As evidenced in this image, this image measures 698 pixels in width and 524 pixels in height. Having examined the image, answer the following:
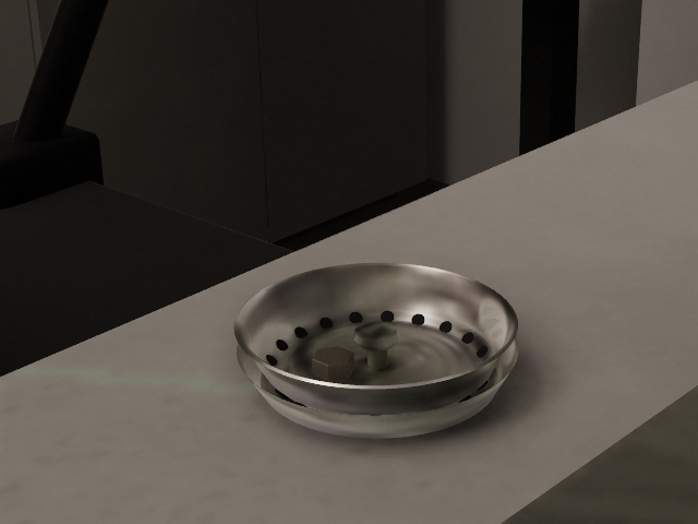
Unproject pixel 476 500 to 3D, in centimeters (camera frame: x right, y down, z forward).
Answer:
(3.0, 5.6, 33.3)

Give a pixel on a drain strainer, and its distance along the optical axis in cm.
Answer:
[408, 324], 41.4 cm

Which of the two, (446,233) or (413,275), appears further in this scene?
(446,233)

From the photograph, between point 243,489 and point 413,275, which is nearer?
point 243,489

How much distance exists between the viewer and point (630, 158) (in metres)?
0.552

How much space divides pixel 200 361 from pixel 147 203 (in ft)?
1.145

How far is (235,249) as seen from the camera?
68.0 cm

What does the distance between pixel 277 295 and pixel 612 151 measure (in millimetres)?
206

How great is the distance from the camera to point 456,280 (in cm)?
40.9

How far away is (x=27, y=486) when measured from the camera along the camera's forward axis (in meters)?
0.344

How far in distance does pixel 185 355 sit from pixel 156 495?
74 mm

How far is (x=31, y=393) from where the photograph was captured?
38.7 centimetres

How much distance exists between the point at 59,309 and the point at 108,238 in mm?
82

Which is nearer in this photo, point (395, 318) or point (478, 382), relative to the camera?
point (478, 382)

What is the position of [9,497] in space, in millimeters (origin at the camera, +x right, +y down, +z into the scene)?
(-81, 56, 339)

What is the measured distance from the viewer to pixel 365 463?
34.9 centimetres

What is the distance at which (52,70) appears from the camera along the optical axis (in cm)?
75.0

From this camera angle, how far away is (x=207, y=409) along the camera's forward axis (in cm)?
37.6
